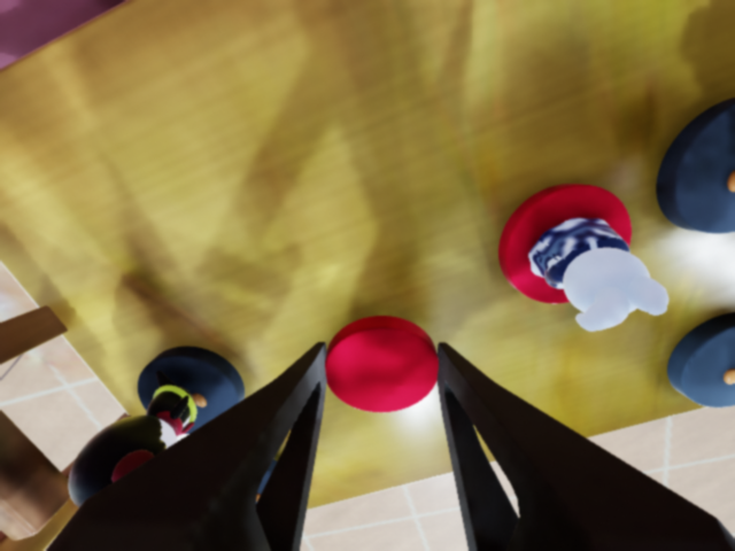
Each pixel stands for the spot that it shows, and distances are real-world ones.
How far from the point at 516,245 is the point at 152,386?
6.40 inches

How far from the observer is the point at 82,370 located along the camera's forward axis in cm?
112.2

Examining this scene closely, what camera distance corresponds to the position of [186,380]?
0.125 meters

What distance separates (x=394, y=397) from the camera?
117 mm

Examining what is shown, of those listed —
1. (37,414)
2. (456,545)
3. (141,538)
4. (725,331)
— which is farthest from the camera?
(456,545)

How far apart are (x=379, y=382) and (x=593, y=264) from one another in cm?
8.1

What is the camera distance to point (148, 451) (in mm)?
89

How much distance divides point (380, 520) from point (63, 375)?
1531 mm

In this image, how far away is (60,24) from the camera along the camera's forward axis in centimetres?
14.6

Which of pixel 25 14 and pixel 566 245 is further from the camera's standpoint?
pixel 25 14

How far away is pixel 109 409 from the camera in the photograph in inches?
46.70

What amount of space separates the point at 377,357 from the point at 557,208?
8.3 cm

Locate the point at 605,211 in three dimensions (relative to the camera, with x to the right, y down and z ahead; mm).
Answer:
(84, -22, 100)

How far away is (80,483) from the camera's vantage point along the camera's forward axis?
8.4 centimetres

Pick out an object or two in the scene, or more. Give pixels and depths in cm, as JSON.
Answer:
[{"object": "figurine", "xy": [588, 235], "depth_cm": 9.0}]

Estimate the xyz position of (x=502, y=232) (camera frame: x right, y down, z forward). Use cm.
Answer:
(5.2, -1.7, 11.0)

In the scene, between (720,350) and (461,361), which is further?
(720,350)

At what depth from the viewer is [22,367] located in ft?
3.673
